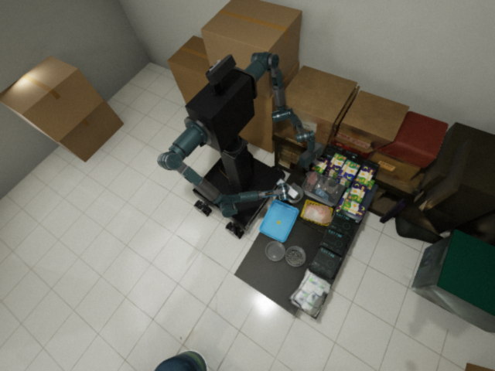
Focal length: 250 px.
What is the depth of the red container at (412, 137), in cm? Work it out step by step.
Actual size ≈ 30.5 cm
Endpoints: (404, 160), (422, 114)
Size in pixels = sqrt((422 - 404)^2 + (160 - 114)^2) = 49 px
Depth = focal length * actual size / size in pixels = 250 * 30.5 / 49 = 155.6 cm
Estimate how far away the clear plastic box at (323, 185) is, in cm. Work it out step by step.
Actual size ≈ 17.0 cm
Endpoints: (317, 200), (327, 177)
Size in pixels = sqrt((327 - 317)^2 + (200 - 177)^2) = 25 px
Depth = focal length * actual size / size in pixels = 250 * 17.0 / 25 = 170.0 cm
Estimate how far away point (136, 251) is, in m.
2.181
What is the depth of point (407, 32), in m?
1.472
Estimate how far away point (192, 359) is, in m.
1.621
